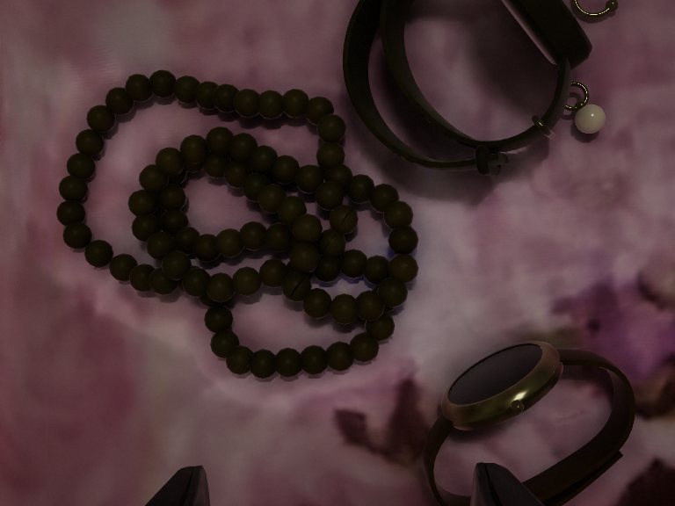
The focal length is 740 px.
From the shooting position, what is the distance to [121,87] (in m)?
0.231

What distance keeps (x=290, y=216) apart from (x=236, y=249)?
0.020 m

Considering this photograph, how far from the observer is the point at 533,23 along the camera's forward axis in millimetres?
181

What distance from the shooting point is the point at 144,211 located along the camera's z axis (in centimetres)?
22.0

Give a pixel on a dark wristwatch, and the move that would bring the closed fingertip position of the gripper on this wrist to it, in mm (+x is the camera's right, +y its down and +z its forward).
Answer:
(555, 44), offset (55, -87, 82)

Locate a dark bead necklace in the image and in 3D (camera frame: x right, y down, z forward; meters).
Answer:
(400,242), at (0.018, -0.003, 0.207)

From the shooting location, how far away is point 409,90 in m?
0.202

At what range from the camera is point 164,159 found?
0.716ft

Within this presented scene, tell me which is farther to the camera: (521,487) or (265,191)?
(265,191)

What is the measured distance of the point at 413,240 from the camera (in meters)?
0.208

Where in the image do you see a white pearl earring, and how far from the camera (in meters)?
[585,119], 0.205 meters

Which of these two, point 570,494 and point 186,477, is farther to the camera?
point 570,494

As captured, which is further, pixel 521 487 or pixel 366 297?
pixel 366 297

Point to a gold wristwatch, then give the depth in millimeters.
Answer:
(541,366), 186 millimeters

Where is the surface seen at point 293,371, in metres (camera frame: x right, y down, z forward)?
(-0.013, 0.034, 0.214)

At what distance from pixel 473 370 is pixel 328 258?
0.052 meters

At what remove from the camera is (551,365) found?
0.186 m

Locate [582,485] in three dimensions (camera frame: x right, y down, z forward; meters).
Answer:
(0.065, 0.062, 0.196)

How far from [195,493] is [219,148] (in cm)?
14.2

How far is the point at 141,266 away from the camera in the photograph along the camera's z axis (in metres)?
0.222

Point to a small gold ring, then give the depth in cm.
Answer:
[609,7], 21.1 cm

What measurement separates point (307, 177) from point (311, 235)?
0.018 metres
